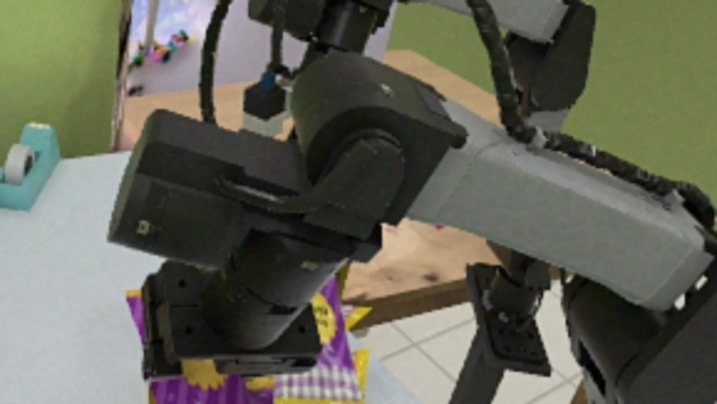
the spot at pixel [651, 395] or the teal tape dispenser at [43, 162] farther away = The teal tape dispenser at [43, 162]
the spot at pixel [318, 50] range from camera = 78.3 cm
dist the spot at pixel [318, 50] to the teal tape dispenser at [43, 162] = 55.9 cm
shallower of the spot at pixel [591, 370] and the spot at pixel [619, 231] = The spot at pixel [619, 231]
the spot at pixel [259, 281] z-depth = 41.6 cm
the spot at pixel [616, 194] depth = 43.6 cm
